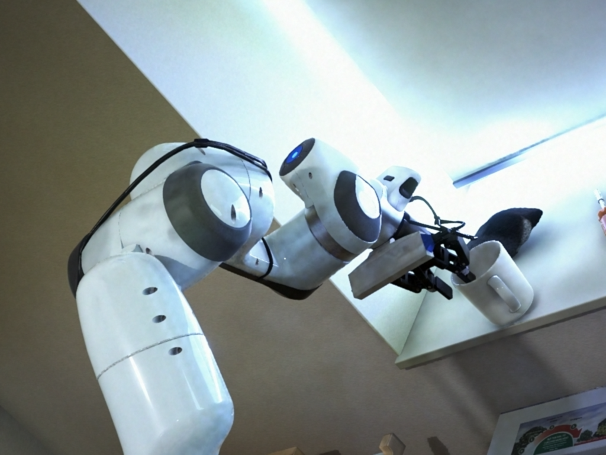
what is distance between the white mug at (x=492, y=298) and the point at (x=319, y=256)
A) 126 cm
B) 63 cm
C) 31 cm
C
Distance, the point at (x=335, y=335) to the point at (x=31, y=11)?
A) 70 cm
B) 37 cm
A
If I'm looking through this camera, how far away is the white mug at (x=492, y=298)?
A) 105 cm
B) 285 cm
C) 173 cm
C
In the actual world, the point at (x=384, y=185) is how far from the point at (x=473, y=403)?
A) 18 cm
B) 45 cm
C) 29 cm
D) 11 cm
B
The point at (x=384, y=185) and the point at (x=252, y=237): which one is nearer to the camera?
A) the point at (x=252, y=237)
B) the point at (x=384, y=185)
A
